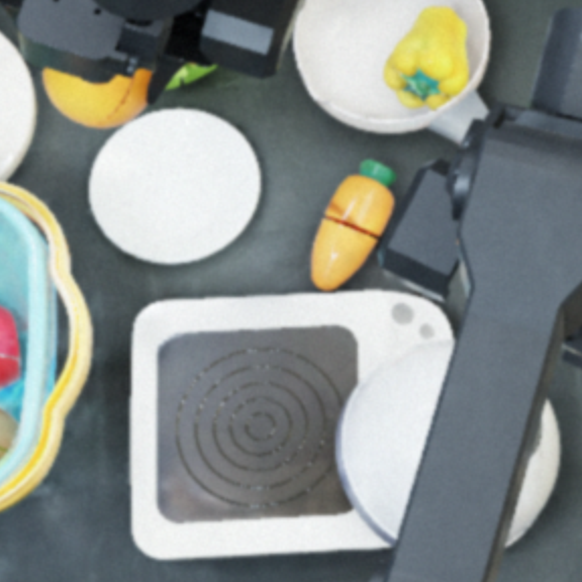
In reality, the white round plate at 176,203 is 0.10 m wide.
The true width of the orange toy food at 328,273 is 0.03 m.
